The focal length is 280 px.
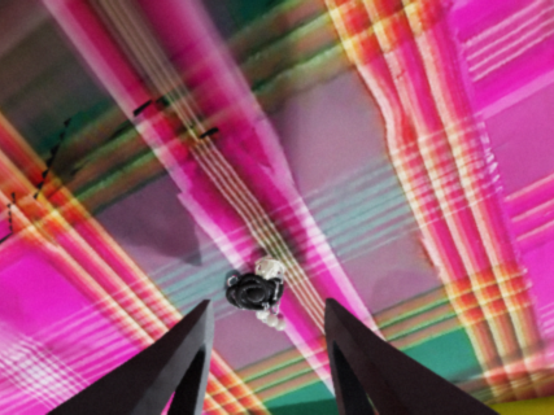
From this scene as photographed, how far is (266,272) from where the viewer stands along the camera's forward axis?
0.12m

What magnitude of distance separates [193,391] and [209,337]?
0.057 feet

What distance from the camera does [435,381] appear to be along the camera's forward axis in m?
0.06

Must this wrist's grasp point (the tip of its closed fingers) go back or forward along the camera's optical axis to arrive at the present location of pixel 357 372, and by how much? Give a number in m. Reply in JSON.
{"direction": "back", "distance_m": 0.037}

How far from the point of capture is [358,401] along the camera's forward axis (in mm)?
85

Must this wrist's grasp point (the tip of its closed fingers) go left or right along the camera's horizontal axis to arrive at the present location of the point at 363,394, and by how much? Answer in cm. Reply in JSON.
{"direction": "right", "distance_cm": 3.0}

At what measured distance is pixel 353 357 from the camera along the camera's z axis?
0.07 meters

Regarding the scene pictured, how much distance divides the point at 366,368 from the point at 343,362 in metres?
0.03

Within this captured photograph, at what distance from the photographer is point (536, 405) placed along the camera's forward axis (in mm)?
160

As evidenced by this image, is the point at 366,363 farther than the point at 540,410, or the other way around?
the point at 540,410

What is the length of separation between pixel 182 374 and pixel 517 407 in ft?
0.64

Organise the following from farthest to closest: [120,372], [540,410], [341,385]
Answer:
[540,410] → [341,385] → [120,372]

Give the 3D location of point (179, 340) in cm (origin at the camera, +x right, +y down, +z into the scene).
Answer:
(-2.6, 3.7, 7.2)

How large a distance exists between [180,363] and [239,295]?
51mm

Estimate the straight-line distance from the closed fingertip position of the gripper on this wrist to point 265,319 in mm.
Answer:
30

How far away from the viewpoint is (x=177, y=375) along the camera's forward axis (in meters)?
0.07

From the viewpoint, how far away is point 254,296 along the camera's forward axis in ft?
0.40

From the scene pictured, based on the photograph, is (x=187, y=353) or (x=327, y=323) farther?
(x=327, y=323)

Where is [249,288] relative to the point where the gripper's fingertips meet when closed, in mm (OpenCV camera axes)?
(-9, -4, 14)

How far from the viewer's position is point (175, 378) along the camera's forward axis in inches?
2.65

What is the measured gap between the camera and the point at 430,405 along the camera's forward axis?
5.0cm

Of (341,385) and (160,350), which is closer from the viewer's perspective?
(160,350)

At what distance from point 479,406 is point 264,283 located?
0.273 feet

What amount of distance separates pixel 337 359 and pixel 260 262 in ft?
0.15

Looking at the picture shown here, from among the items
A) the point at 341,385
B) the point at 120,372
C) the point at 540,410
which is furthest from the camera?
the point at 540,410

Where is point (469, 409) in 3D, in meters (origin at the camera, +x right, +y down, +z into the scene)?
(0.033, 0.036, 0.049)

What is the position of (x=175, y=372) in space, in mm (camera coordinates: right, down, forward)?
(-25, 42, 67)
